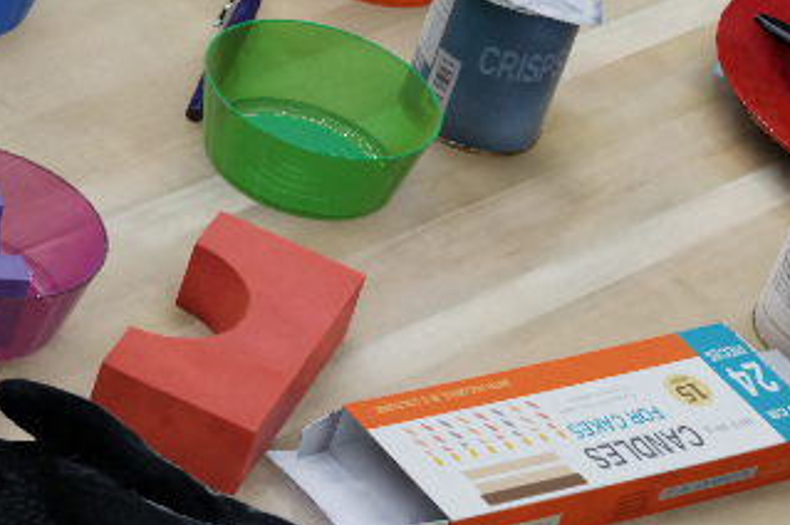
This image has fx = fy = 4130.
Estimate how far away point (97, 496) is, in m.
1.68
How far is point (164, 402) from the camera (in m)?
1.78
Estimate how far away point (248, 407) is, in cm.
178.4
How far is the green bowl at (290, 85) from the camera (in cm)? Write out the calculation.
True size ≈ 10.9 cm
Edge pixels: (203, 85), (420, 158)
Apparent size = √((420 − 203)² + (158 − 85)²) = 229 px
Depth = focal length × true size ÷ apparent size = 4130 × 10.9 ÷ 229 = 196.6 cm
